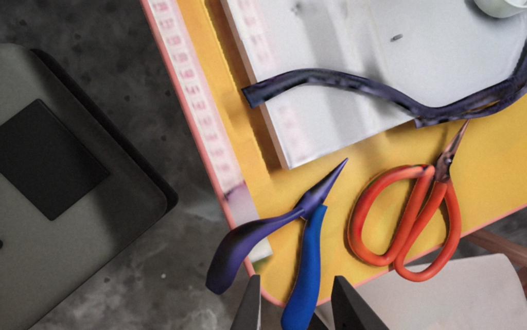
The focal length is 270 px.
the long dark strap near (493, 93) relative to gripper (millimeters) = 138 to the right, 48 up, 108 forward
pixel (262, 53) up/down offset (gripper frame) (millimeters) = 73 up
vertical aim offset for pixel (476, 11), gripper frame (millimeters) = 94 up
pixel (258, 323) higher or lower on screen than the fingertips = lower
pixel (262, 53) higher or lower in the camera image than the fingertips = higher
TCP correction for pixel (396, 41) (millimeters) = 69 to the right, 78 up
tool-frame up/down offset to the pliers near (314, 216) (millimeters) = 21 down
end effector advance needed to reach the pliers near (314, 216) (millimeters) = 67
